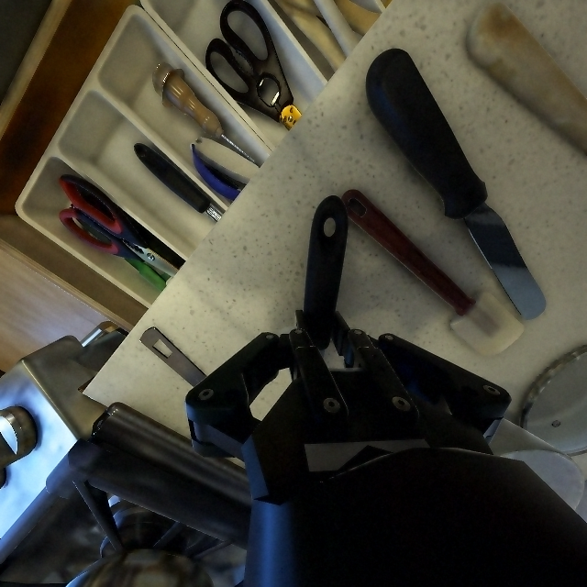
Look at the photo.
I want to know how far the red handled scissors at 132,246 is from the camera. Measure in cm. A rough figure will do.
Approx. 28 centimeters
What's the distance to the red handled small spatula at 483,323 from the camera position? Measure in cm. A rough figure will do.
Approx. 19 centimeters
what depth is the black handled utensil at 462,195 at
Measure in cm. A rough figure will do.
Approx. 15 centimeters
Judge whether the black spatula at 322,306 lies more than 7.6 centimeters away from the camera.
Yep
Q: distance between the dark handled scissors at 273,112 and the red handled scissors at 132,246? Measure in cm. A rough figure will do.
Approx. 27 centimeters
What depth would a depth sensor at the camera report for the stovetop grates at 127,480? Measure in cm. A rough figure will do.
Approx. 18 centimeters
Does the spot at 66,275 appear deeper in the image than the spot at 447,69?
Yep
